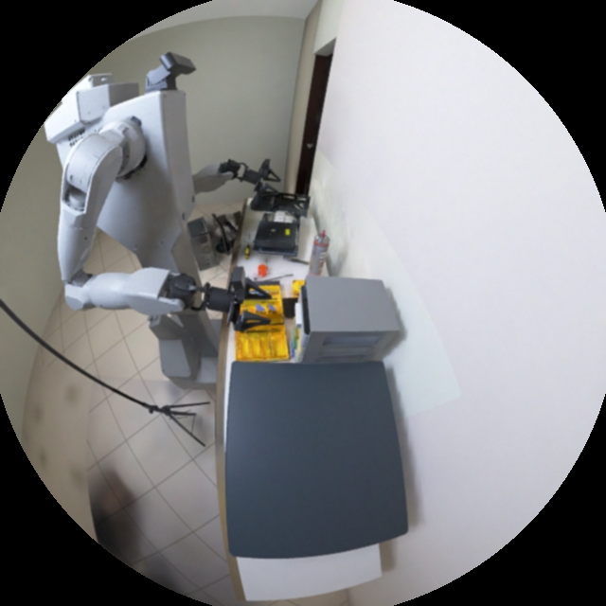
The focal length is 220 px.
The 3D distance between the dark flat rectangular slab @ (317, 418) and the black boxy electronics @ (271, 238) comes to 659 mm.
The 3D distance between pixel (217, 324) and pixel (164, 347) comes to 459 mm.
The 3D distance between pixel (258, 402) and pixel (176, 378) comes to 1095 mm.
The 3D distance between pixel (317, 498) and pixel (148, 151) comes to 838 mm.
